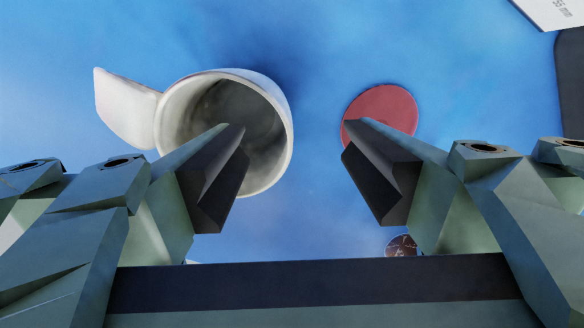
| the spot at pixel (174, 109) relative offset (hand frame) | Left: 0.07 meters, up: 0.01 meters, forward: 0.02 meters |
| gripper tip distance to the spot at pixel (219, 117) | 0.12 meters |
| measured fingertip distance to the spot at pixel (199, 123) | 0.11 meters |
